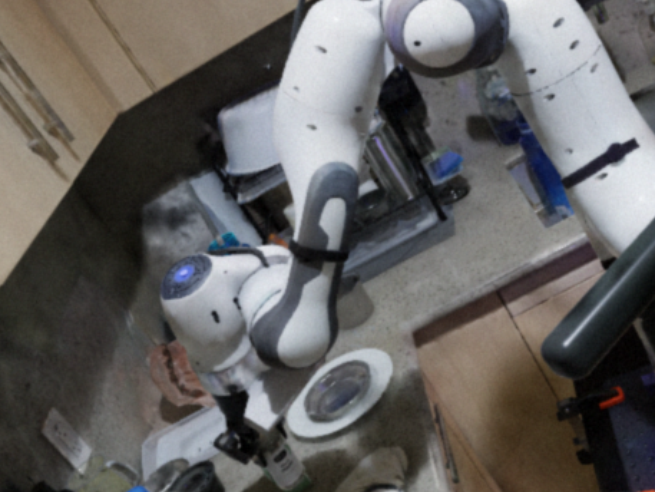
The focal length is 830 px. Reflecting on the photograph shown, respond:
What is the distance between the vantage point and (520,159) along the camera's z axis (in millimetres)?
1983

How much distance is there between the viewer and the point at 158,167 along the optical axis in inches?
82.62

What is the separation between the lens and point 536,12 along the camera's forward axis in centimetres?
83.4

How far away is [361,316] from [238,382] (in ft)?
2.233

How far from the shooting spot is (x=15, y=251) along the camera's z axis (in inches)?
43.03

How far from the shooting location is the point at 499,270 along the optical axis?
1599 mm

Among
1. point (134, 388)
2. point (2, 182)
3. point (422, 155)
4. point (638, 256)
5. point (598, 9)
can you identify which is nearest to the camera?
point (638, 256)

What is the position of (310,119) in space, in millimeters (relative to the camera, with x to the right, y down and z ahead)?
(-18, -135, 892)

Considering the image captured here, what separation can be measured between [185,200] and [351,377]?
0.797 m

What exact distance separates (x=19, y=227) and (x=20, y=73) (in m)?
0.314

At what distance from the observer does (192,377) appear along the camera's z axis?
1.727m

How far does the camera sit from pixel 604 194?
0.888 meters

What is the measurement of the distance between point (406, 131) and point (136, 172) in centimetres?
68.2

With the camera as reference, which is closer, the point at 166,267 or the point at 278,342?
the point at 278,342

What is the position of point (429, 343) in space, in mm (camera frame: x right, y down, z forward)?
(206, 197, 1665)

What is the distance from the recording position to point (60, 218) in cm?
195.2

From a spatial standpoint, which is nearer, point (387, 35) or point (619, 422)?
point (387, 35)
